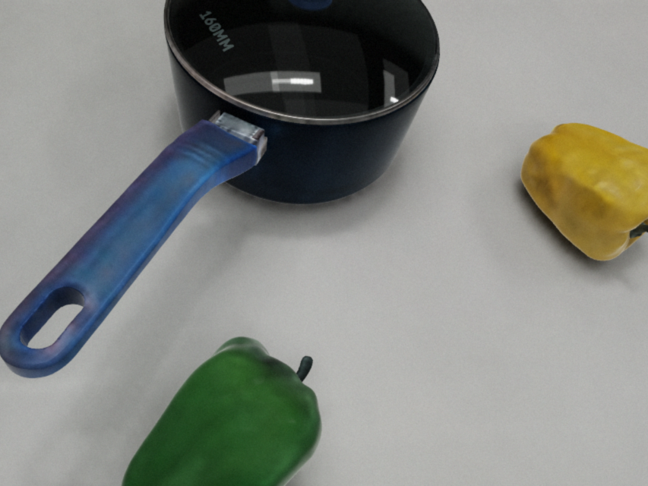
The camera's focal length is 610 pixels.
[INFO] the green bell pepper near (x=252, y=425) camera depth: 25.6cm
[INFO] deeper of the yellow bell pepper near (x=617, y=201) and point (x=186, y=405): The yellow bell pepper near (x=617, y=201)
[INFO] point-to-point distance the green bell pepper near (x=252, y=425)–the dark blue pot near (x=305, y=151): 16.2cm
[INFO] further back: the dark blue pot near (x=305, y=151) or point (x=11, y=484): The dark blue pot near (x=305, y=151)
[INFO] camera-to-point (x=526, y=360) distance: 37.2cm
[INFO] shallower of point (x=500, y=26) and point (x=155, y=471): Point (x=155, y=471)
[INFO] which nearer point (x=593, y=322) vs point (x=411, y=483): Point (x=411, y=483)
[INFO] measured distance point (x=11, y=484) to the yellow bell pepper near (x=617, y=201): 36.6cm
